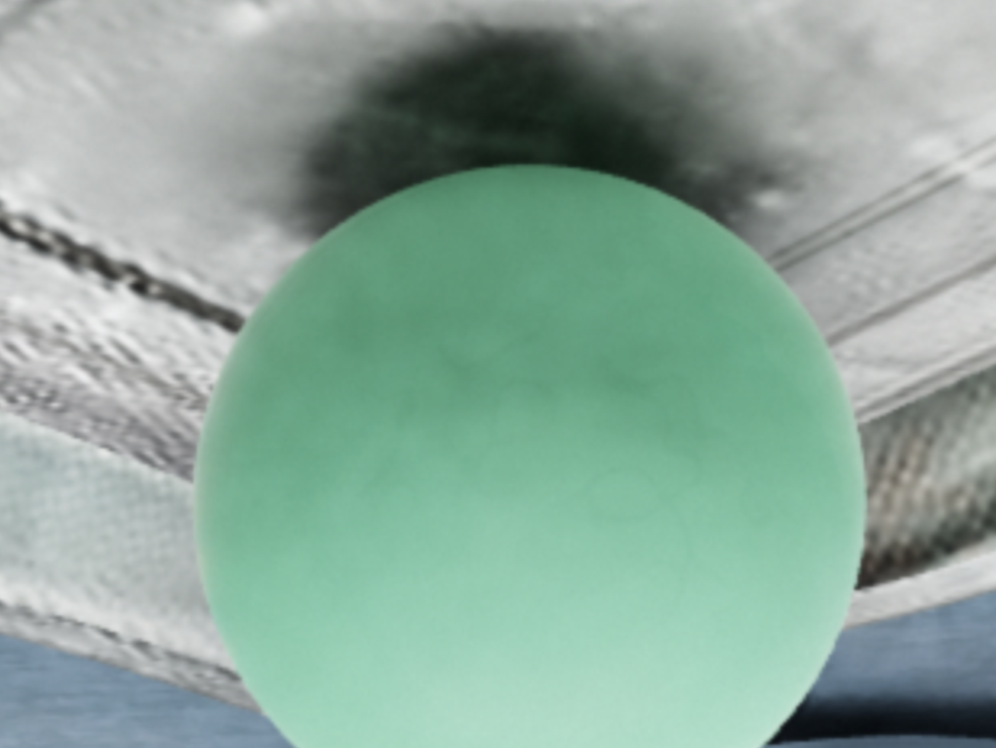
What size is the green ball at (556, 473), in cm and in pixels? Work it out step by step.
Physical span: about 6.0 cm
Endpoints: (290, 741), (766, 264)
Apparent span = sqrt((766 - 290)^2 + (741 - 264)^2) = 674 px
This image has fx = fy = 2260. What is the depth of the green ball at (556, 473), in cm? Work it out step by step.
Depth = focal length * physical span / apparent span = 2260 * 6.0 / 674 = 20.1 cm
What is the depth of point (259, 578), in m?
0.194
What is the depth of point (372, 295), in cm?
19.4
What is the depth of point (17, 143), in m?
0.218
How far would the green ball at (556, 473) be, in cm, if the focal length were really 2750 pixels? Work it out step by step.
Depth = focal length * physical span / apparent span = 2750 * 6.0 / 674 = 24.5 cm
